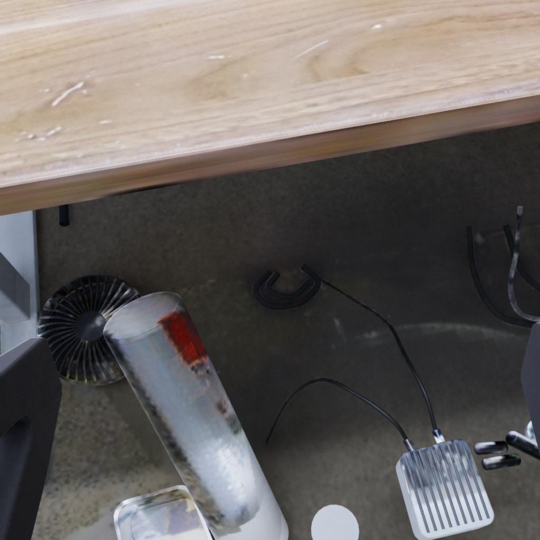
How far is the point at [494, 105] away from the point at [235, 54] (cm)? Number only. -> 14.2
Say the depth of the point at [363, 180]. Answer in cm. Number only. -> 135.2
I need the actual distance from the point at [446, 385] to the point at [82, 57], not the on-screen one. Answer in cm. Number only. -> 95.2
